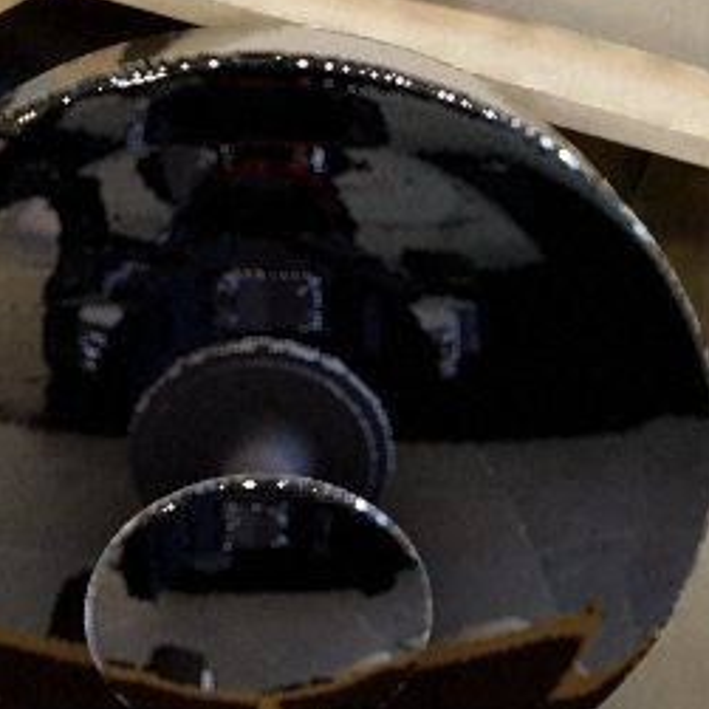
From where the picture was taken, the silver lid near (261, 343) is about 5.8 inches away.
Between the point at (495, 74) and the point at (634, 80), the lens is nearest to the point at (495, 74).
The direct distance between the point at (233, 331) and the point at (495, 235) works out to 1.4 inches.
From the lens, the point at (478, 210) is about 5.6 inches away.
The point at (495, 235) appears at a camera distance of 5.7 inches.
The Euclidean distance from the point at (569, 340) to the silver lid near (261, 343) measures 1.5 inches.
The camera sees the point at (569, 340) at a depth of 5.9 inches.
